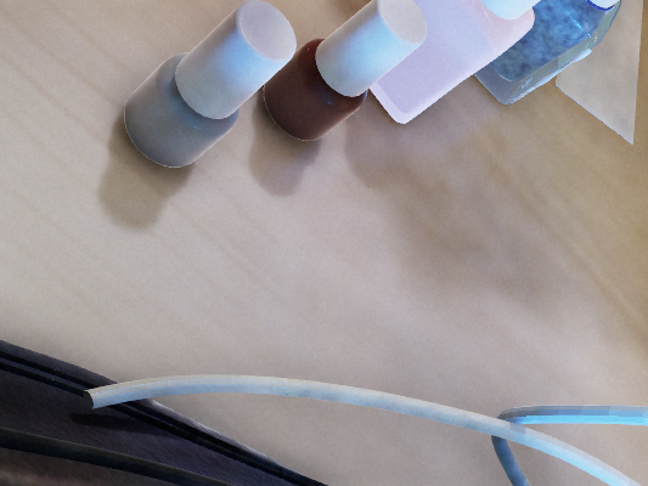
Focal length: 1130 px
Estimate the distance between the camera and the white cable at (404,407). (Unit: inches)
8.6
If you measured straight from the bottle at (178,122) to the spot at pixel (26,472) with a ruler, what would you get, in inches?
3.5
which one is more distant the spot at pixel (275,433) or the spot at pixel (592,312)
spot at pixel (592,312)
What is the distance between the spot at pixel (642,329) and the white cable at (404,407), measured point to point, in inches?
5.4
Distance of the spot at pixel (496,301) relative to the spot at pixel (512,242), in inches?
0.9
